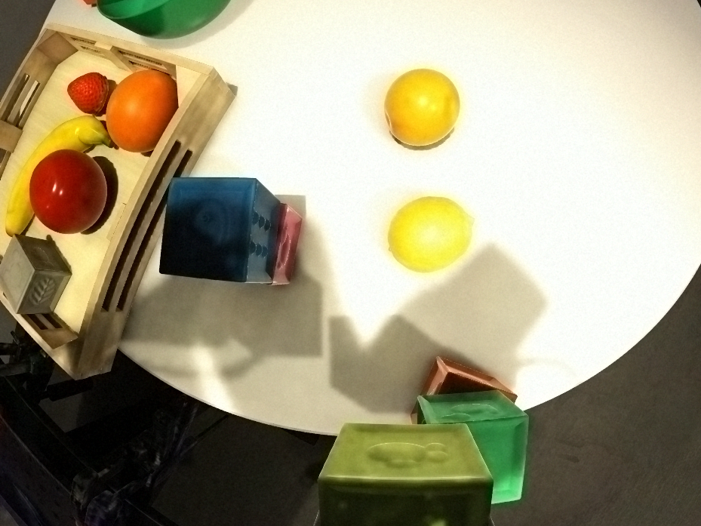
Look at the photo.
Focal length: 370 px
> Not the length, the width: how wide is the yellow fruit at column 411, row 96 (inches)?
Approximately 2.3 inches.
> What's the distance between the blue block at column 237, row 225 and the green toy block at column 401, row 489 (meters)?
It comes to 0.147 meters.
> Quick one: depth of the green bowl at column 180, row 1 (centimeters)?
Depth: 22.9 centimeters.
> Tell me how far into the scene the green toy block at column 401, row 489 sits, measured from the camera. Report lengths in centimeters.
Roughly 9.6 centimeters from the viewpoint.
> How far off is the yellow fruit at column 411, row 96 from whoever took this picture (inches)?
About 9.7 inches from the camera.
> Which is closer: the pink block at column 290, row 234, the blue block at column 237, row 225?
I'd say the blue block.
